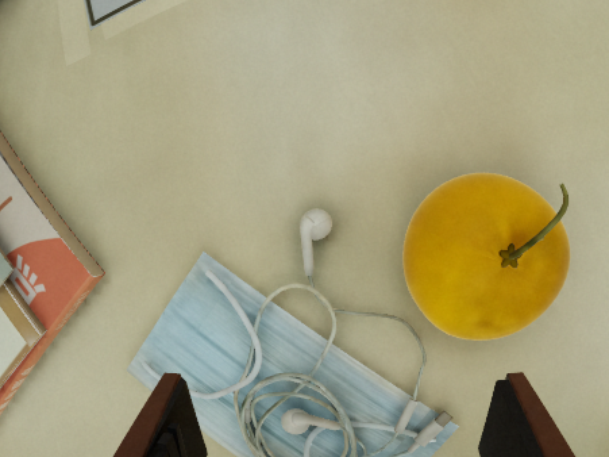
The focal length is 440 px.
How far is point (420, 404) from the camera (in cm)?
23.5
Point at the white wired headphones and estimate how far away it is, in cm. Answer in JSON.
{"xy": [309, 229], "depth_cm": 21.2}
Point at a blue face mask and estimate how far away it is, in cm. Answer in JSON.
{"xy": [203, 334], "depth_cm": 23.2}
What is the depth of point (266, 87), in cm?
21.6
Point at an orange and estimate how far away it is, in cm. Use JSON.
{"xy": [485, 225], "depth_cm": 16.2}
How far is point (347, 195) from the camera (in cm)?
22.3
